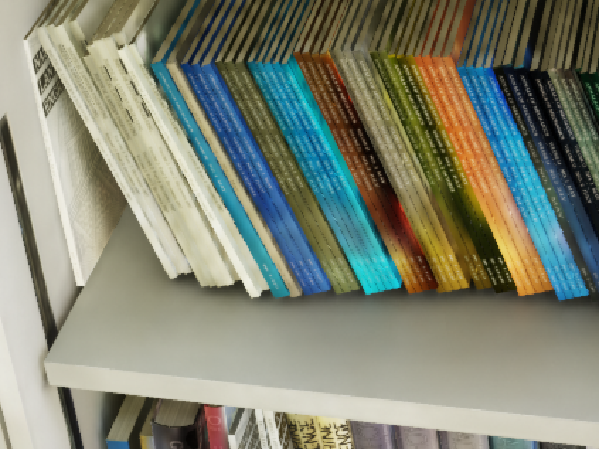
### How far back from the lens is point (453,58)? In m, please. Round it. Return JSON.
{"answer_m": 1.2}

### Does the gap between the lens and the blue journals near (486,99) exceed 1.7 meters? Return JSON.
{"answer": false}

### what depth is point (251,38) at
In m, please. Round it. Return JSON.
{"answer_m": 1.3}

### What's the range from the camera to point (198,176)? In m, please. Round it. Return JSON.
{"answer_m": 1.3}

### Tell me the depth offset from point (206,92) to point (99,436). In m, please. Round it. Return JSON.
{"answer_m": 0.2}

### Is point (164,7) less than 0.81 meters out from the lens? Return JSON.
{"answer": false}

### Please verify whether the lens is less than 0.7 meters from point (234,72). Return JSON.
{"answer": false}

